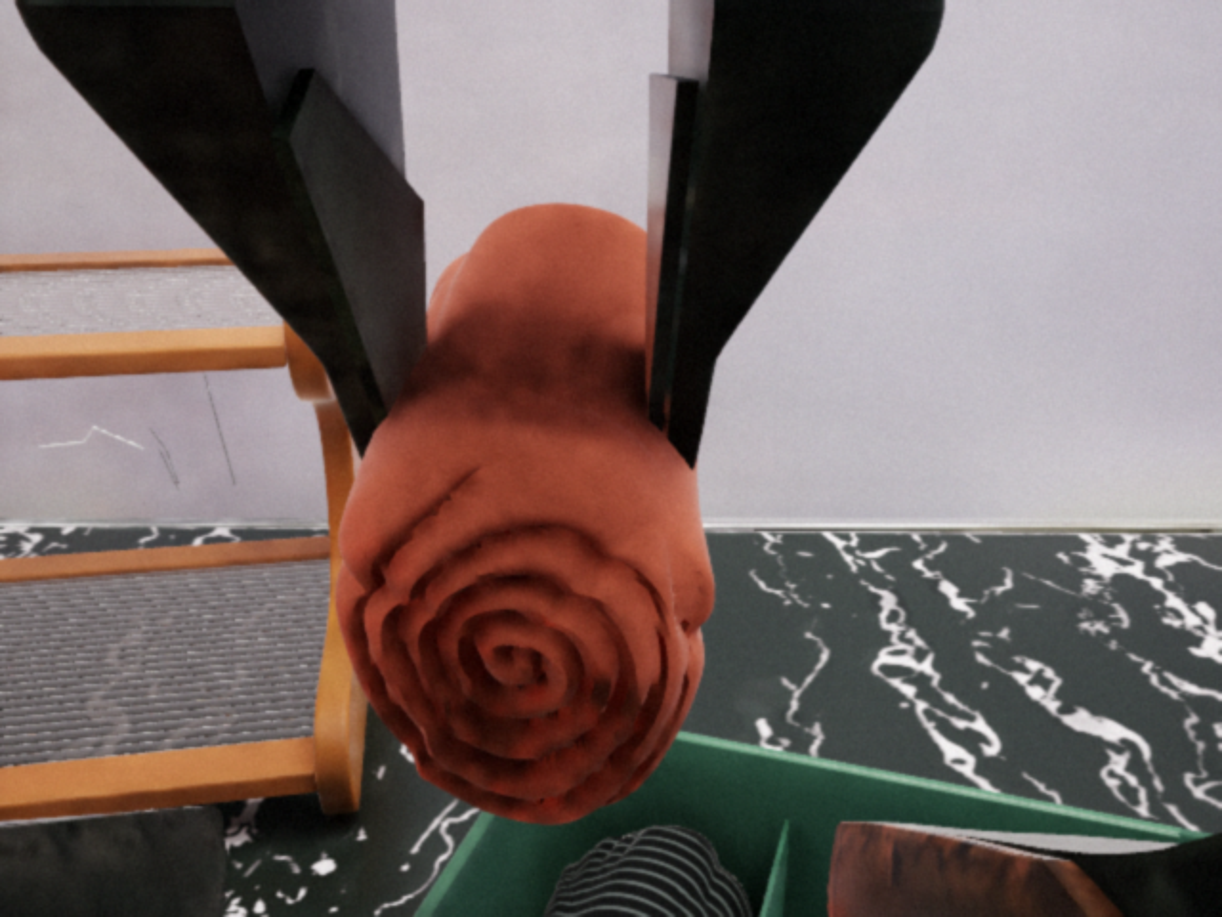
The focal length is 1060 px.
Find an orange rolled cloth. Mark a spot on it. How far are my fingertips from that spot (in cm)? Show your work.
Where the fingertips would meet: pixel (508, 796), depth ≈ 11.6 cm
Orange rolled cloth: pixel (562, 629), depth ≈ 11.6 cm
Ahead = object depth - fingertip depth = 11.6 - 11.6 = 0.0 cm
Right of the fingertips ≈ 0.6 cm
Down from the fingertips ≈ -1.8 cm
Distance = √(ahead² + right² + down²) = √(0.0² + 0.6² + (-1.8)²) = 1.9 cm
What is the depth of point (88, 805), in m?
0.34
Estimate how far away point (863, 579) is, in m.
0.53
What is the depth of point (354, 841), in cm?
35.5
